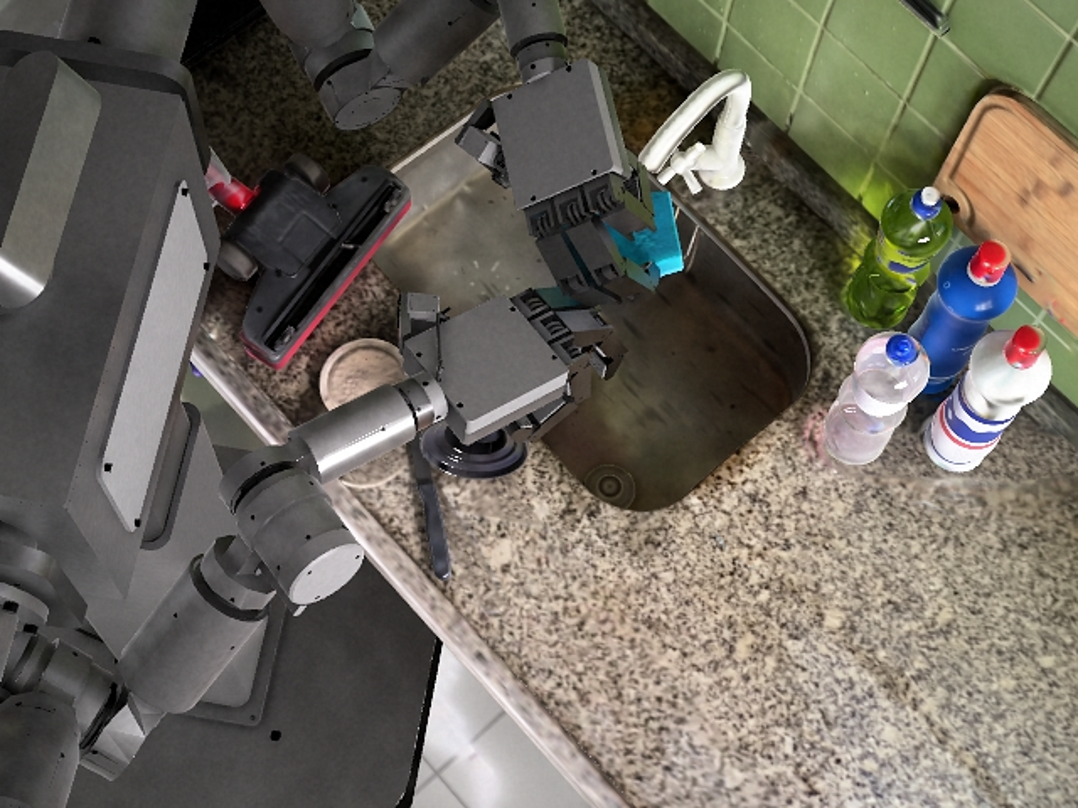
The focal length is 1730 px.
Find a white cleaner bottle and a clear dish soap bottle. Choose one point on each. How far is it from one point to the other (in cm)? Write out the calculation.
White cleaner bottle: pixel (991, 406), depth ≈ 151.4 cm
Clear dish soap bottle: pixel (861, 404), depth ≈ 154.5 cm
Gap in the image plane ≈ 10.8 cm
Depth gap = 154.5 - 151.4 = 3.1 cm
Straight-line distance = √(gap in the image plane² + depth gap²) = √(10.8² + 3.1²) = 11.2 cm
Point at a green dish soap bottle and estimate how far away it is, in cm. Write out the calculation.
Pixel: (895, 268)
Edges: (867, 244), (928, 274)
Apparent span = √((928 - 867)² + (274 - 244)²) = 68 px
Physical span ≈ 6.3 cm
Depth = focal length · physical span / apparent span = 1730 · 6.3 / 68 = 160.3 cm
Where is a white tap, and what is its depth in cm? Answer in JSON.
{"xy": [723, 155], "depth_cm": 172.5}
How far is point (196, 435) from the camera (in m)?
1.540
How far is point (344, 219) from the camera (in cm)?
170.3
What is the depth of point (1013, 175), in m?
1.476
